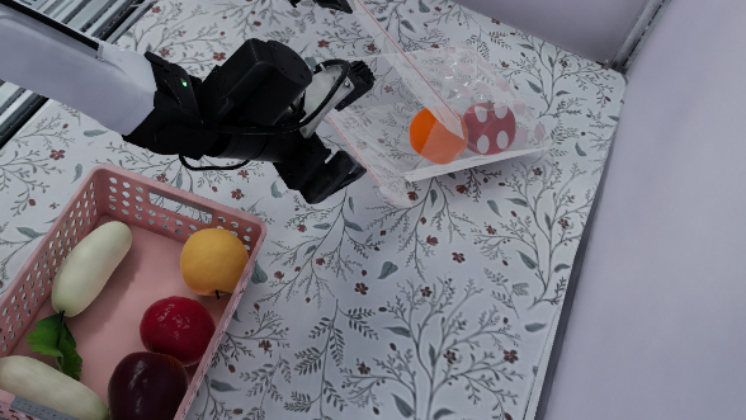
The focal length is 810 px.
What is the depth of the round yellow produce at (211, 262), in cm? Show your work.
Real span ≈ 7.8 cm
Edge pixels: (196, 292), (228, 229)
Apparent span = √((228 − 196)² + (292 − 229)²) = 71 px
Depth = focal length × real span / apparent span = 810 × 7.8 / 71 = 89.0 cm
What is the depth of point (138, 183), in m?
0.909
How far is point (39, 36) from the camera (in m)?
0.634
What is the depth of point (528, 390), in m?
0.939
